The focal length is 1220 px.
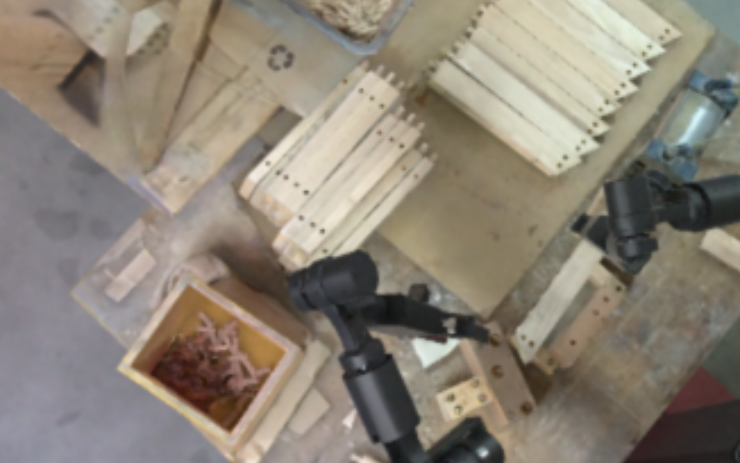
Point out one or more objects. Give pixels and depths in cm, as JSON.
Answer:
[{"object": "pale wooden slat", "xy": [536, 332], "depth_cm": 191.8}, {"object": "yellow wooden box", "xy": [166, 330], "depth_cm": 189.5}]

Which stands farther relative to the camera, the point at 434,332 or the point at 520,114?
the point at 520,114

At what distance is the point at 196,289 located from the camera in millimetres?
1910

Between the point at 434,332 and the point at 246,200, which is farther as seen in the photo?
the point at 246,200

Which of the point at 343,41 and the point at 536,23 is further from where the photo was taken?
the point at 536,23

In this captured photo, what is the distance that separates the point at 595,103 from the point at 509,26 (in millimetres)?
202

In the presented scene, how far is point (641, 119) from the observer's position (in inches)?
83.56

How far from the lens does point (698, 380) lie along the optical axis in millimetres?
2726

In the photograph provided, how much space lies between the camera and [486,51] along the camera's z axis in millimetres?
2108

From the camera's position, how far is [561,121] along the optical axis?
6.790 feet

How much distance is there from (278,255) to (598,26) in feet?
2.26

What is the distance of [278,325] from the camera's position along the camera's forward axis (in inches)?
78.67

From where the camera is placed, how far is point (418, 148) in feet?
6.72

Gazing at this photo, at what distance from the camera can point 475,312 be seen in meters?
2.04

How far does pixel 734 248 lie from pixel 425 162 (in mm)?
554

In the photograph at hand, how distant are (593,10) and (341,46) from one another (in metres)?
0.46

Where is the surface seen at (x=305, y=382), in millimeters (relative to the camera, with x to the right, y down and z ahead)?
(-104, 243, 1982)

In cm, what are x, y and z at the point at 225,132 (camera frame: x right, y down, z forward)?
(-23.3, -16.0, 199.2)
